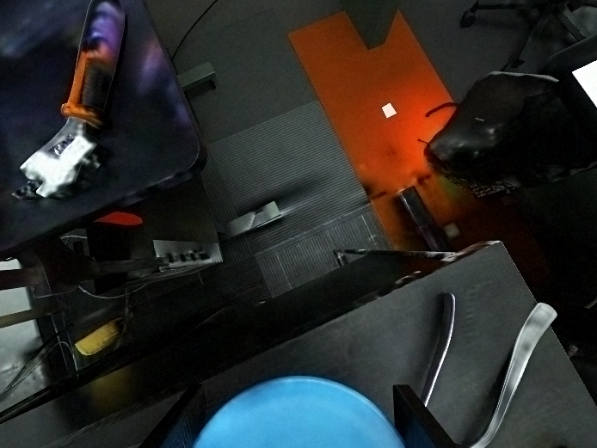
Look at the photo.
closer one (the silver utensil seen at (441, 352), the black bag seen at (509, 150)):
The silver utensil.
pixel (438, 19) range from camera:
1.030 meters.
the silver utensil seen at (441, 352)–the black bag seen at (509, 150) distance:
0.894 meters.
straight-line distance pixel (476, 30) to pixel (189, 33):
1.543 meters.
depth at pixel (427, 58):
1.002 meters.
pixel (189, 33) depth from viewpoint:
1.075 meters.
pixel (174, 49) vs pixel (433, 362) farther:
Pixel (174, 49).
